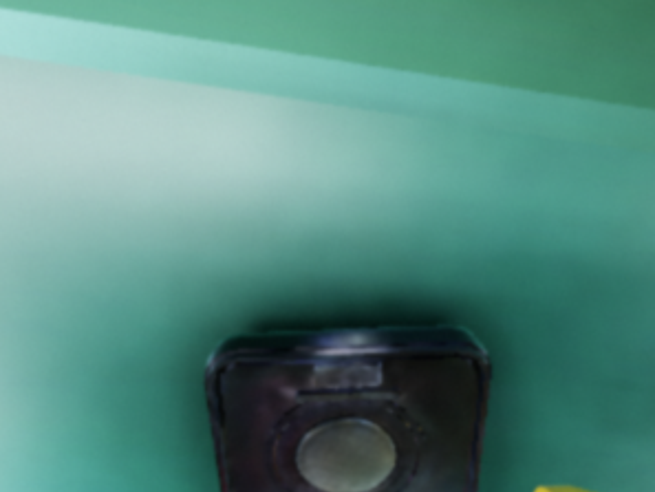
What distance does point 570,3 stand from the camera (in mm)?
74

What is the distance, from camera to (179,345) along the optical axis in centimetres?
9.2

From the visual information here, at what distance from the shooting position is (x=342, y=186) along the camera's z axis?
0.270 ft

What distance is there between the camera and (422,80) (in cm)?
7.7

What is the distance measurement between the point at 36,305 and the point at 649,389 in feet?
0.36

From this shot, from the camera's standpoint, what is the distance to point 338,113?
0.256 feet

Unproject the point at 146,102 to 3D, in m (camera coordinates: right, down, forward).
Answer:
(-0.026, -0.021, 0.077)

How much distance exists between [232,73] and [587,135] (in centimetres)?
5.3

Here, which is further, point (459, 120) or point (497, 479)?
point (497, 479)

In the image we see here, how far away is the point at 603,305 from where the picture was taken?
0.300 feet

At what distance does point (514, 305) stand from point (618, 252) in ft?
0.06

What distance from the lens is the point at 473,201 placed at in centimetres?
8.4

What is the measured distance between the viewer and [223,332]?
9.1 centimetres

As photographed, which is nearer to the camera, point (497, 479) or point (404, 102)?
point (404, 102)

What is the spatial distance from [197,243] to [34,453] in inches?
2.23

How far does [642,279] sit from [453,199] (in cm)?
3.6

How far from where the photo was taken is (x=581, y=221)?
8.6 cm

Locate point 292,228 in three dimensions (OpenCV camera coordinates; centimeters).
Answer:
(-0.6, -0.3, 8.4)

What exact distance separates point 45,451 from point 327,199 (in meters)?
0.07

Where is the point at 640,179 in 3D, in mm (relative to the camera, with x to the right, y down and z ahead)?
(48, -10, 84)
